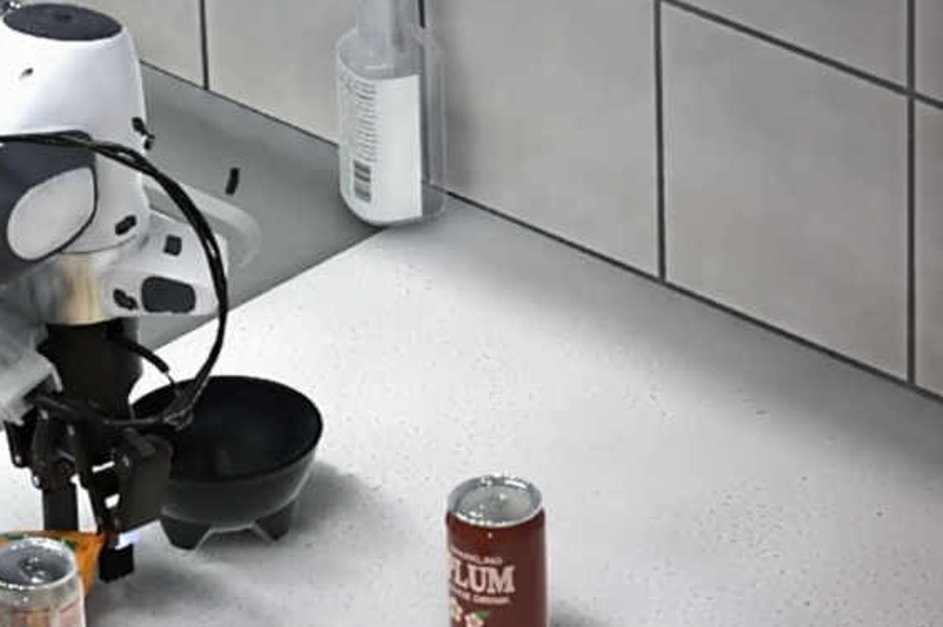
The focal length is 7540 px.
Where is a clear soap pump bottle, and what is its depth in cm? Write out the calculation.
Pixel: (378, 184)
Endpoints: (337, 55), (441, 51)
Span in pixels = sqrt((441 - 337)**2 + (55 - 51)**2) = 104 px
True span ~ 6.6 cm
Depth = focal length * true span / span in pixels = 7540 * 6.6 / 104 = 478.5 cm
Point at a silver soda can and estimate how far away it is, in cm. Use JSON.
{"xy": [15, 596], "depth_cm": 425.1}
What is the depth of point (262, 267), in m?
4.756
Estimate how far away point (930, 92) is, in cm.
446.1
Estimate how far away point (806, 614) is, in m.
4.363
